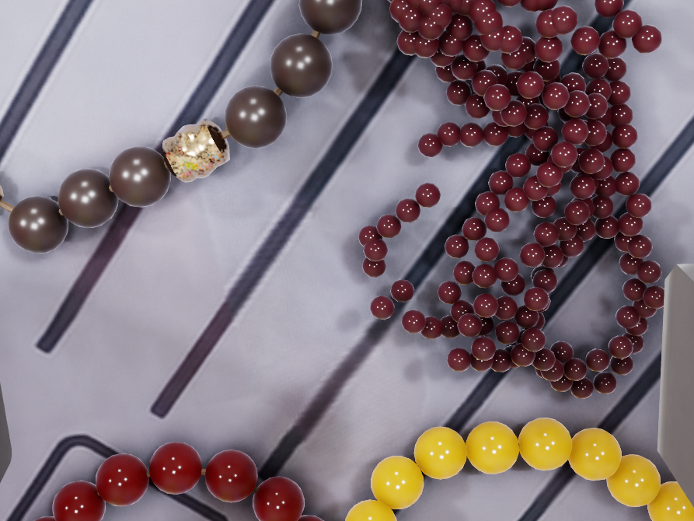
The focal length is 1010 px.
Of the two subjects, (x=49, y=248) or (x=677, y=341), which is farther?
(x=49, y=248)

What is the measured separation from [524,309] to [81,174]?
0.196 feet

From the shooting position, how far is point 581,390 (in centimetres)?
14.2

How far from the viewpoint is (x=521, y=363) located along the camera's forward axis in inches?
5.27

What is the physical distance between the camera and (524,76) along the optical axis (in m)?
0.121

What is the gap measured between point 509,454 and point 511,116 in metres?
0.049

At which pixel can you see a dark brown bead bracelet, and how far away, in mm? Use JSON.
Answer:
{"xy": [331, 8], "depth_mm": 119}

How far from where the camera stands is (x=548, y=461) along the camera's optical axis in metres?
0.144

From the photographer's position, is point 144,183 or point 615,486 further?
point 615,486

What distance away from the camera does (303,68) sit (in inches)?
4.72

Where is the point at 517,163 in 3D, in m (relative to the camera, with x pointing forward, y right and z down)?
(0.129, 0.022, -0.012)

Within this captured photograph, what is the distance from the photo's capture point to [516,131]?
0.427 feet

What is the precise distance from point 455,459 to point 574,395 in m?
0.019

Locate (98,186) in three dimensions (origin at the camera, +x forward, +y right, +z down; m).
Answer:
(0.126, -0.031, -0.009)

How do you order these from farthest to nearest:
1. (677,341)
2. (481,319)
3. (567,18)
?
(481,319)
(567,18)
(677,341)

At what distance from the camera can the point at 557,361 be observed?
139 mm

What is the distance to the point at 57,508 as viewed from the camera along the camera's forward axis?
0.144 m
